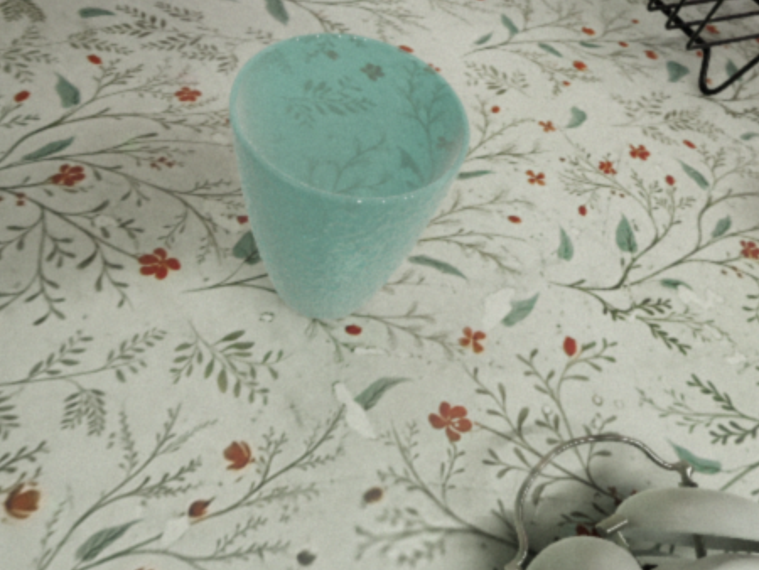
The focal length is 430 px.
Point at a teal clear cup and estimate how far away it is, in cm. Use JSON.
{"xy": [322, 137], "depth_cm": 18.6}
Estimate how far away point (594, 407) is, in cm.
21.5
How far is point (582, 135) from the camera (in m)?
0.30
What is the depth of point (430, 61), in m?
0.32
